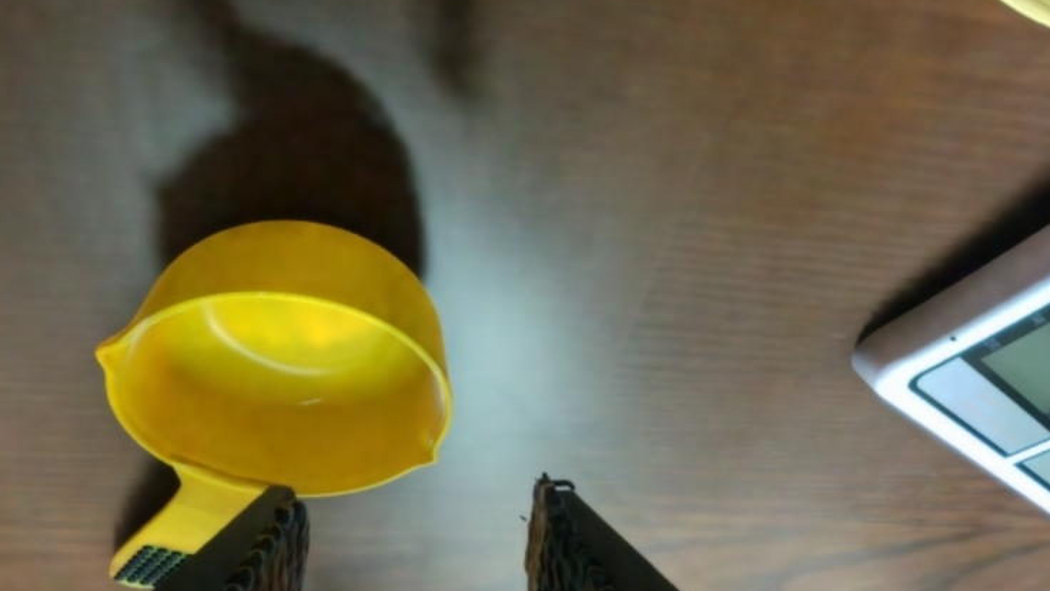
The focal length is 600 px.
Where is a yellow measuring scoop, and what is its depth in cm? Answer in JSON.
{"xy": [343, 403], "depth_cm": 15.2}
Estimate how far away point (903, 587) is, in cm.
26.9
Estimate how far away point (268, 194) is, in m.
0.125
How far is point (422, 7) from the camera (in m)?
0.108
